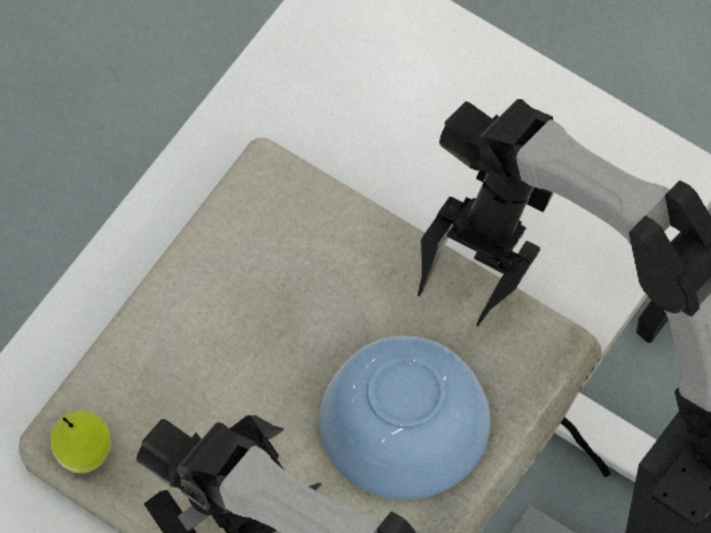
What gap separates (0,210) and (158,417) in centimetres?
110.0

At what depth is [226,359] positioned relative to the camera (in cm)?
458.2

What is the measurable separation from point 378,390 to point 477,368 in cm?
15.8

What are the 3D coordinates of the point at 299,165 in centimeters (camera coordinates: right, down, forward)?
(-6.8, -12.2, 470.0)

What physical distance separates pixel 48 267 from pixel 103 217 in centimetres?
11.0

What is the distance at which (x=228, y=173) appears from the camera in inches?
184.90

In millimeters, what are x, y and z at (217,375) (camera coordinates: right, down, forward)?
(-162, 128, 4572)

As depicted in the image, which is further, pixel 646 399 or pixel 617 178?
pixel 646 399

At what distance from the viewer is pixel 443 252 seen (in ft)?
15.254

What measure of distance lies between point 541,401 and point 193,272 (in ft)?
1.456

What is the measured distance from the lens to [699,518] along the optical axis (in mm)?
4617

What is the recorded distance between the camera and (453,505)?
177.24 inches

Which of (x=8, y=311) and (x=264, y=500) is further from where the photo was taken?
(x=8, y=311)

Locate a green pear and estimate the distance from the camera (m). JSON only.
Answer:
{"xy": [71, 447], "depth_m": 4.465}

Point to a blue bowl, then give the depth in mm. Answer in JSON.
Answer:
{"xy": [421, 446], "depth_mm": 4454}

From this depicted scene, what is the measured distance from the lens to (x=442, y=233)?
4543 millimetres

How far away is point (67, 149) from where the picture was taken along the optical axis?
562.7cm

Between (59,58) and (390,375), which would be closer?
(390,375)

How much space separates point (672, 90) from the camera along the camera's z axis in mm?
5683
